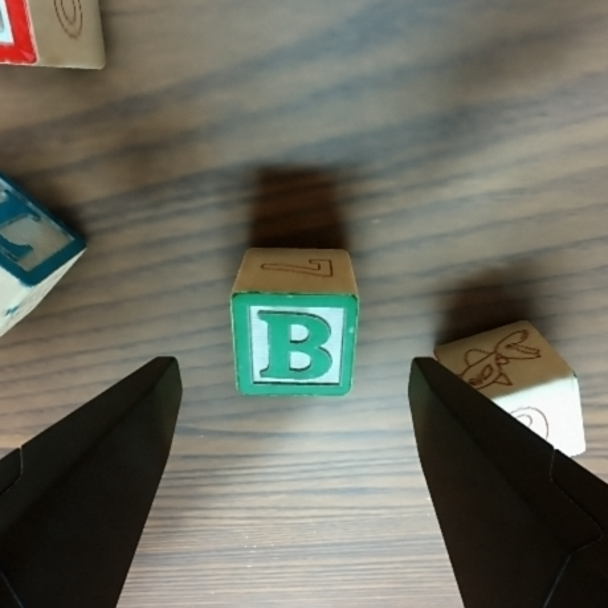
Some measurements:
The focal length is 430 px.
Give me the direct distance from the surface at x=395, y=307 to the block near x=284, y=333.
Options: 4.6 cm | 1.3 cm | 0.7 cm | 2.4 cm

4.6 cm

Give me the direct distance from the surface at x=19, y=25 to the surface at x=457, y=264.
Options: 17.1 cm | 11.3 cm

11.3 cm

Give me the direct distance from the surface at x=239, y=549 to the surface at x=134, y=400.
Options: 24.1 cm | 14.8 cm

14.8 cm

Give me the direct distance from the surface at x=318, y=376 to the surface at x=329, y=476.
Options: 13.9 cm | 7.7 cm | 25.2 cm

7.7 cm

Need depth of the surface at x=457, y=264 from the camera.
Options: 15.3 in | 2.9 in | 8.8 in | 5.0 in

5.0 in

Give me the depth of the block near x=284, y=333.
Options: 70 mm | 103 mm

103 mm

